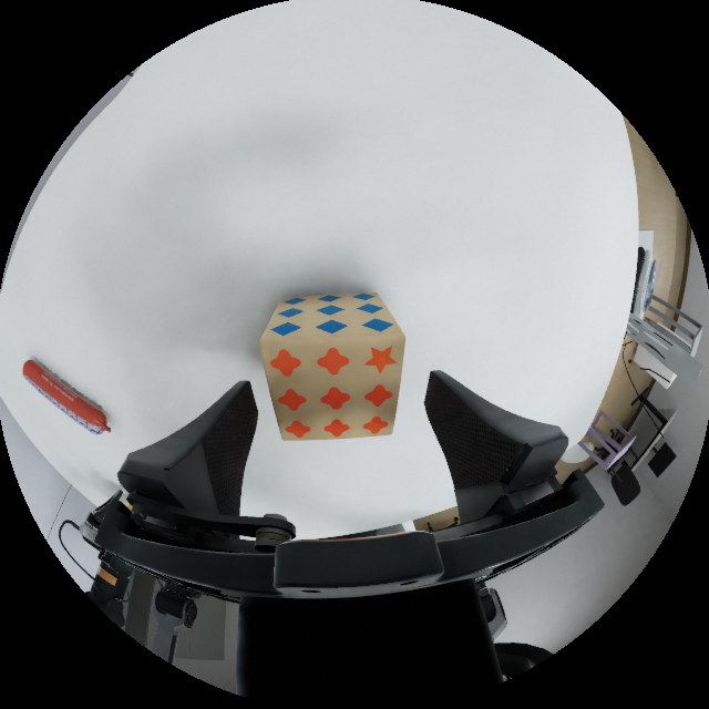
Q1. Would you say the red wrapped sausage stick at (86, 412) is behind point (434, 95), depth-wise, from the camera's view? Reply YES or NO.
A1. YES

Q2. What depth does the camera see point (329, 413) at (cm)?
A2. 10.8 centimeters

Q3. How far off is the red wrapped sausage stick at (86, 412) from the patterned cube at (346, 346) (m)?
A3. 0.282 meters

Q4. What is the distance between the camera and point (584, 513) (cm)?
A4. 4.0 centimeters

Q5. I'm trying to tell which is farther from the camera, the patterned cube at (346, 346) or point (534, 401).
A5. point (534, 401)

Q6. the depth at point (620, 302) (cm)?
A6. 16.0 centimeters

